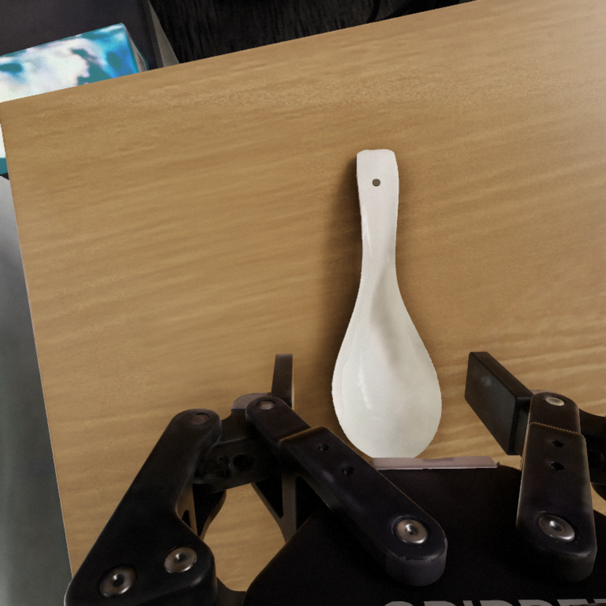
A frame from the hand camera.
offset from gripper axis to point (197, 342) (inches; count right and up as positive): -3.2, +0.1
remaining TCP advance to point (24, 142) (inches): 2.2
left or right from the gripper to point (24, 142): left
